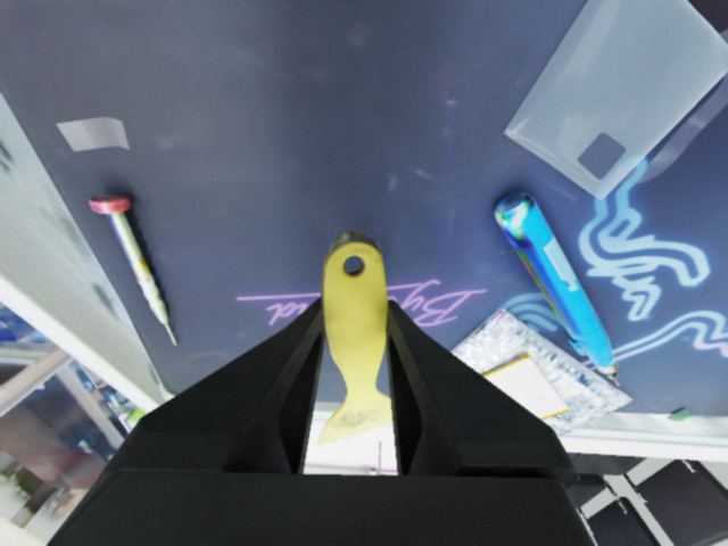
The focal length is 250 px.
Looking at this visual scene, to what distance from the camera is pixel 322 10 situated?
0.104 m

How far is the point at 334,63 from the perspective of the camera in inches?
4.43

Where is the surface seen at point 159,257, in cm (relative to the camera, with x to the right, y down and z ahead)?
(-13.3, -1.0, 16.4)

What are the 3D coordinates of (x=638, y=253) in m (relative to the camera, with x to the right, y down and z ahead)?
(0.172, -0.012, 0.157)

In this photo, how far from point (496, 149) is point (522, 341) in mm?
137

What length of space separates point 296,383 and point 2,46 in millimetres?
196

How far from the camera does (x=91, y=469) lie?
2.739ft

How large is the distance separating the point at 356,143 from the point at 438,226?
66 mm

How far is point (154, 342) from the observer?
20.4cm

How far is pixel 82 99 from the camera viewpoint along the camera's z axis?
0.396ft

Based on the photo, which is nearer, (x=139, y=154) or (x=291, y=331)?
(x=291, y=331)

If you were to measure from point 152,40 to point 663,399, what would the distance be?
445mm

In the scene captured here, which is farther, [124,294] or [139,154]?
[124,294]

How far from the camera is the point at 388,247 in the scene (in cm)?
15.8

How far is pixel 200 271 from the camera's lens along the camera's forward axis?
169mm

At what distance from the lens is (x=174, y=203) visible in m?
0.145
